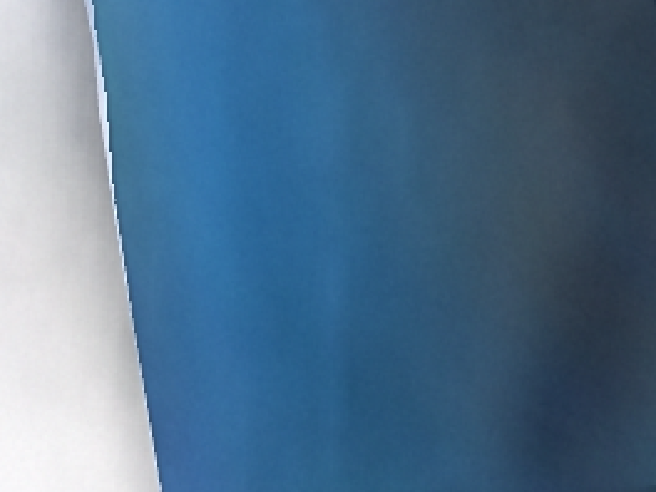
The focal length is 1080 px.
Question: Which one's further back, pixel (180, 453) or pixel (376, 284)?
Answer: pixel (180, 453)

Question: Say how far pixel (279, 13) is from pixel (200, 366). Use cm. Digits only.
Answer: 5.9

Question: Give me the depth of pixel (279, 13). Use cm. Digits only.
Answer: 11.2

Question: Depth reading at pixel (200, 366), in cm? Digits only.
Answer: 15.2

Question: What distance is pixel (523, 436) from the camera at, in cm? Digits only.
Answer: 13.5

